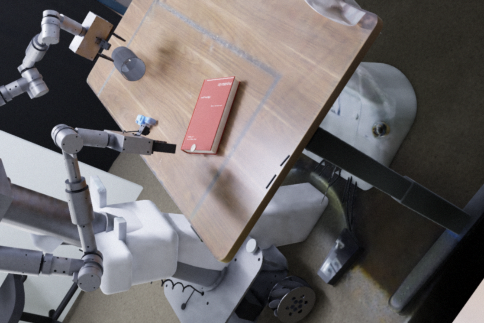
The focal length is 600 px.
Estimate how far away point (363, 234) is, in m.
2.40
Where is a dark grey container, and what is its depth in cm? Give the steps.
Location: (133, 61)
Endpoints: (119, 72), (136, 54)
Span in pixels = sqrt((136 - 119)^2 + (72 - 54)^2) = 25 px
Physical span ≈ 9.2 cm
Distance from the camera = focal length * physical span / span in pixels = 600 * 9.2 / 25 = 220.8 cm
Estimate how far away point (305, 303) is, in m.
2.44
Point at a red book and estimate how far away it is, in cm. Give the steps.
Location: (209, 97)
Endpoints: (197, 153), (223, 77)
Span in pixels = sqrt((223 - 197)^2 + (153 - 77)^2) = 80 px
Physical span ≈ 24.2 cm
Distance from the camera = focal length * physical span / span in pixels = 600 * 24.2 / 80 = 181.5 cm
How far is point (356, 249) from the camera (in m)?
2.35
